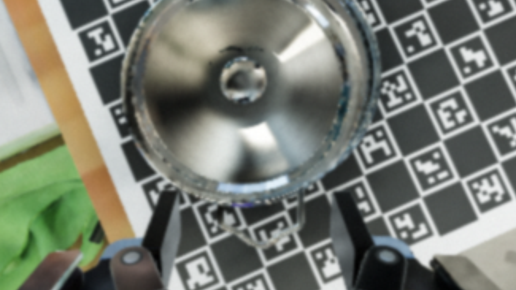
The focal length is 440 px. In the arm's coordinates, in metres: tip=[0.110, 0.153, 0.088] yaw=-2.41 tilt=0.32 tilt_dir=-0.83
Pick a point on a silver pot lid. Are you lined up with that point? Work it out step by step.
Silver pot lid: at (277, 110)
Going straight down, the gripper lands at: (254, 194)
Error right in the picture ≈ 0.008 m
Error up in the picture ≈ 0.041 m
Picture right, in the arm's axes = (cos(yaw), sin(yaw)) = (cos(-2.41), sin(-2.41)) = (-0.744, -0.668)
Picture up, in the arm's axes = (-sin(yaw), cos(yaw)) = (0.668, -0.744)
Move = error right × picture right + error up × picture up = 0.008 × (-0.744, -0.668) + 0.041 × (0.668, -0.744) = (0.021, -0.036) m
Target = tip + move = (0.110, 0.153) + (0.021, -0.036) = (0.131, 0.117) m
Distance to move = √(0.021² + (-0.036)²) = 0.042 m
Lined up (within 0.02 m)? 0.042 ≥ 0.02, so no
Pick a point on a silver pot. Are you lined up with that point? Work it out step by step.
Silver pot: at (343, 0)
Going straight down, the gripper lands at: (254, 194)
Error right in the picture ≈ 0.038 m
Error up in the picture ≈ 0.087 m
Picture right, in the arm's axes = (cos(yaw), sin(yaw)) = (cos(-2.41), sin(-2.41)) = (-0.744, -0.668)
Picture up, in the arm's axes = (-sin(yaw), cos(yaw)) = (0.668, -0.744)
Move = error right × picture right + error up × picture up = 0.038 × (-0.744, -0.668) + 0.087 × (0.668, -0.744) = (0.030, -0.090) m
Target = tip + move = (0.110, 0.153) + (0.030, -0.090) = (0.140, 0.063) m
Distance to move = √(0.030² + (-0.090)²) = 0.095 m
Lined up (within 0.02 m)? 0.095 ≥ 0.02, so no
